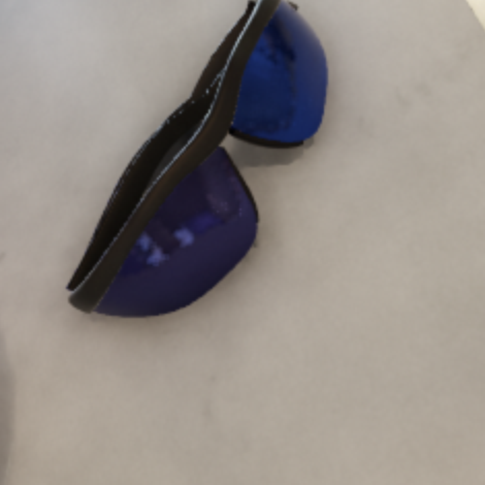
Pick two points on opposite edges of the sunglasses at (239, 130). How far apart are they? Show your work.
Physical size ≈ 12.3 cm
Edge pixels: (116, 315), (310, 24)
Size in pixels = sqrt((310 - 116)^2 + (315 - 24)^2) = 350 px
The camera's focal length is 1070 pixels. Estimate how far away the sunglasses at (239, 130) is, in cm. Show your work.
Distance from the camera = focal length * physical size / size in pixels = 1070 * 12.3 / 350 = 37.6 cm
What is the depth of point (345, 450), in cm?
31.1
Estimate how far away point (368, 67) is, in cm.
37.3
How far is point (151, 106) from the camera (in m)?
0.415
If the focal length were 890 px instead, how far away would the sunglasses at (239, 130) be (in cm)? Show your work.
Distance from the camera = focal length * physical size / size in pixels = 890 * 12.3 / 350 = 31.3 cm
